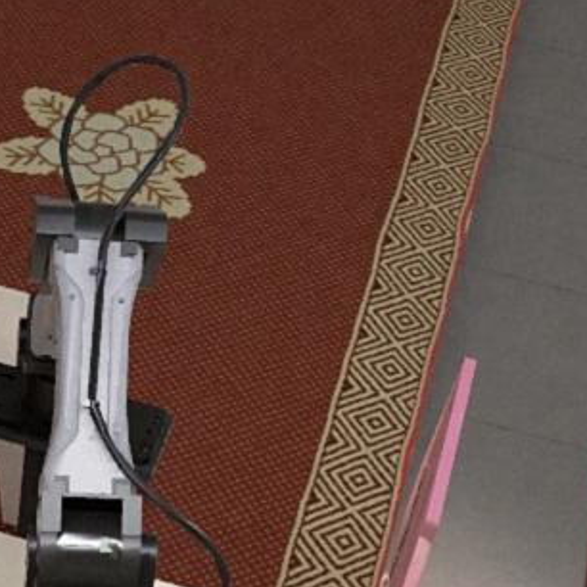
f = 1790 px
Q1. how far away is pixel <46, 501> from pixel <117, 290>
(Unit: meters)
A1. 0.16

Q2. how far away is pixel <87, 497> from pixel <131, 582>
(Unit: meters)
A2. 0.06

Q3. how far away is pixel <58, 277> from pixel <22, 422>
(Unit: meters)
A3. 0.44

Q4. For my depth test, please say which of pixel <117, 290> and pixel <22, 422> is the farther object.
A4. pixel <22, 422>

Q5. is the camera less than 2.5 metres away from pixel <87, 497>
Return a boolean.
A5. true

